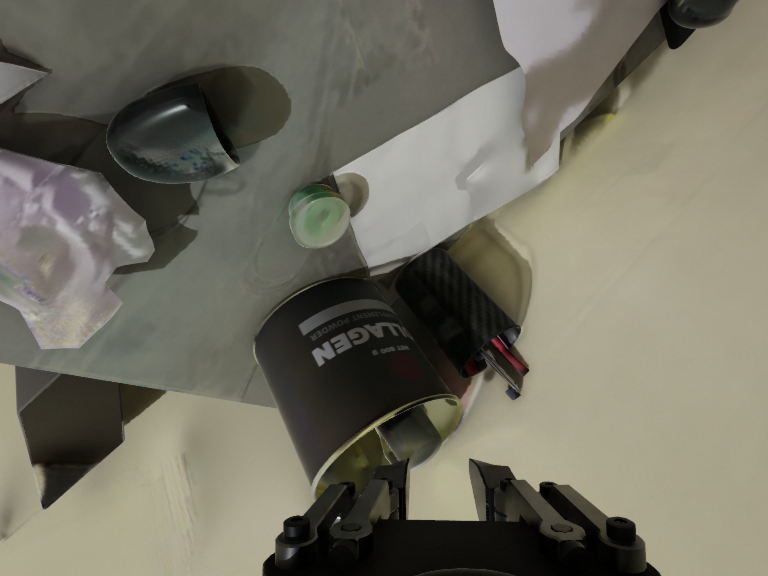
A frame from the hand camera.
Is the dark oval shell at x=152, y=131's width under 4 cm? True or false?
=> False
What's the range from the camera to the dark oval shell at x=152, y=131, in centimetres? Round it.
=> 21 cm
